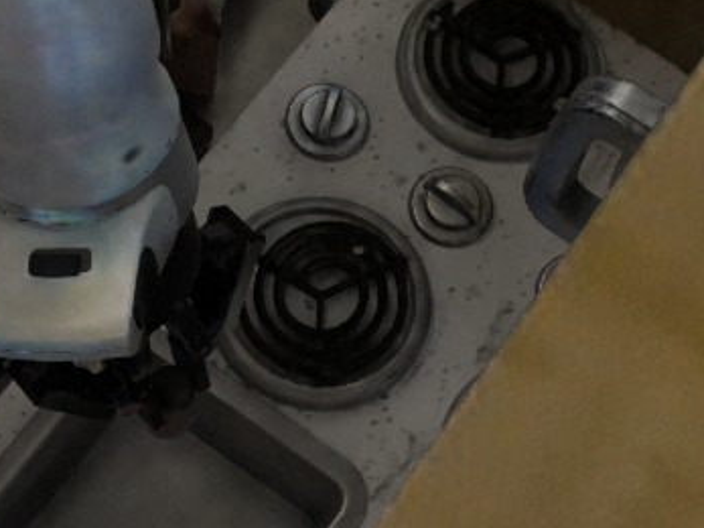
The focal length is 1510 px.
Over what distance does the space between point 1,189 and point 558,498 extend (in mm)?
259

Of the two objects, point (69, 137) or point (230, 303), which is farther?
point (230, 303)

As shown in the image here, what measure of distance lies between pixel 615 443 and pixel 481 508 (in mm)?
46

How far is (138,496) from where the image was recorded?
0.915m

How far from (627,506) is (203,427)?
1.674ft

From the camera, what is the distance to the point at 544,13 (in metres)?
0.980

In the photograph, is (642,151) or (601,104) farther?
(601,104)

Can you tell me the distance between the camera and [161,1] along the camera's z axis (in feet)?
3.169

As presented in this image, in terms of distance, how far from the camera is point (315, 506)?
0.910 meters

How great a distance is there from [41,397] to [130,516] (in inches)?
9.59

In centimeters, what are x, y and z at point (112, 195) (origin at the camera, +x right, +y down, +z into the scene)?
(-9.2, -2.6, 57.8)

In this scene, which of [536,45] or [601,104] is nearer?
[601,104]

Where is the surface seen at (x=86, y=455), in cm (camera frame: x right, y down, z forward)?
(-16.3, 11.7, 92.1)

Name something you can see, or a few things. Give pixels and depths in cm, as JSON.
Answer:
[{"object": "stove knob", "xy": [333, 114], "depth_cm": 93.4}]

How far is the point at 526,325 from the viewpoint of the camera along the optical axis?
18.07 inches

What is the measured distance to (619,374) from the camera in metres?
0.456

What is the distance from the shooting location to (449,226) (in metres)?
0.922

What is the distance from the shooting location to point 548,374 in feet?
1.488
